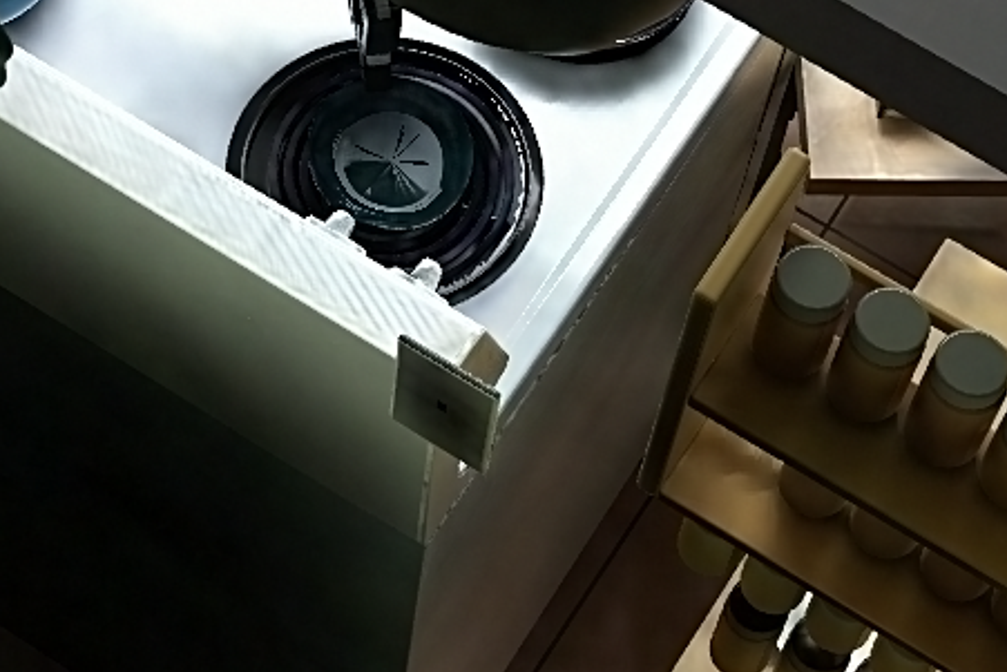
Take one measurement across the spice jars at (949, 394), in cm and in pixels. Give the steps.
Actual size ≈ 4.3 cm
Edges: (920, 379), (995, 417)
Apparent size = sqrt((995 - 920)^2 + (417 - 379)^2) = 84 px
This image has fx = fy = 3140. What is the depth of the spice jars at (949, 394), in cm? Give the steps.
Depth = focal length * actual size / apparent size = 3140 * 4.3 / 84 = 160.7 cm
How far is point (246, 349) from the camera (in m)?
2.228
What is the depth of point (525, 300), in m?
2.402
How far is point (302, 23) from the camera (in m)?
2.500
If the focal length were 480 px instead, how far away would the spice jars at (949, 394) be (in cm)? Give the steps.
Depth = focal length * actual size / apparent size = 480 * 4.3 / 84 = 24.6 cm
